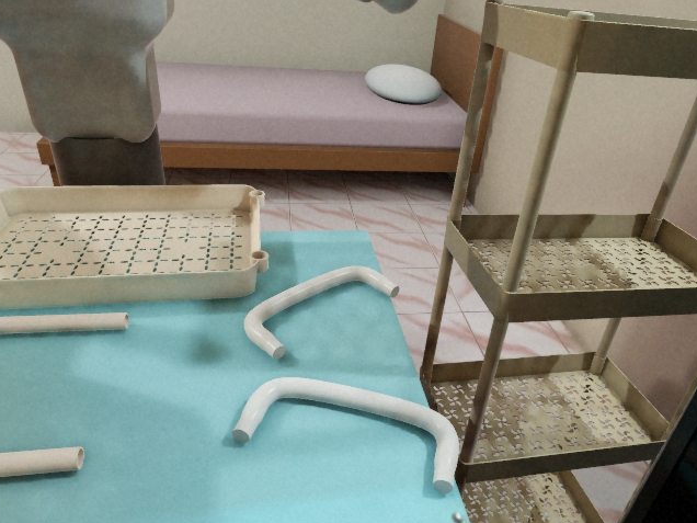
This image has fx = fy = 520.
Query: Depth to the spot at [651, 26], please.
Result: Its depth is about 40.2 centimetres.
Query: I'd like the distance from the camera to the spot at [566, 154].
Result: The spot at [566, 154] sits about 184.0 centimetres away.
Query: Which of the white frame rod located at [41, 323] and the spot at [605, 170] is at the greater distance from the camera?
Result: The spot at [605, 170] is further away.
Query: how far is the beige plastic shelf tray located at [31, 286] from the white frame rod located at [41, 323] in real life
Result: The distance is about 5.3 centimetres.
